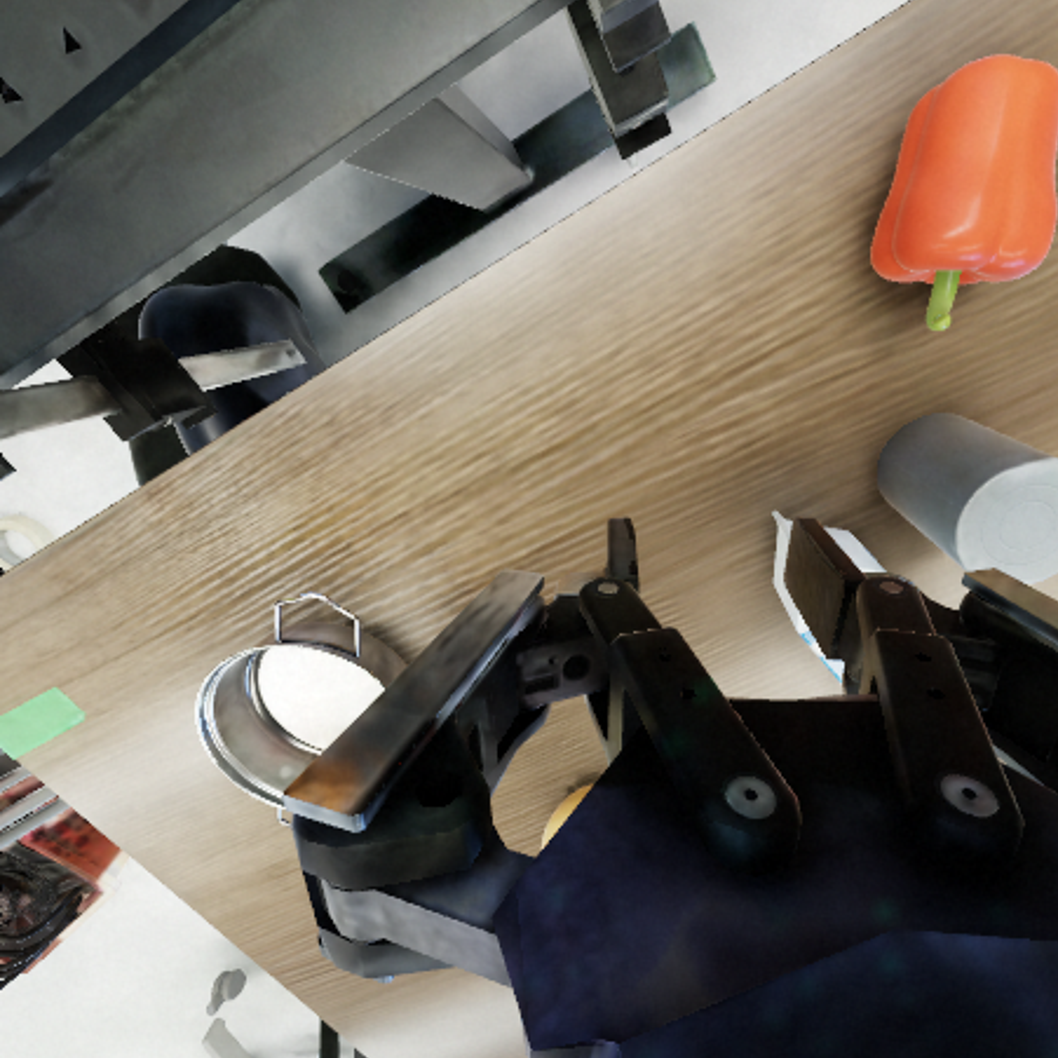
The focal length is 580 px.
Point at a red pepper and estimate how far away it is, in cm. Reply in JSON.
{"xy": [1002, 224], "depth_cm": 16.5}
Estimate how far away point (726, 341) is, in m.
0.222
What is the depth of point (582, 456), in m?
0.241
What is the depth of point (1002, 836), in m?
0.064
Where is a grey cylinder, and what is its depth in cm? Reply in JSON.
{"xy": [1002, 529], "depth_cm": 18.1}
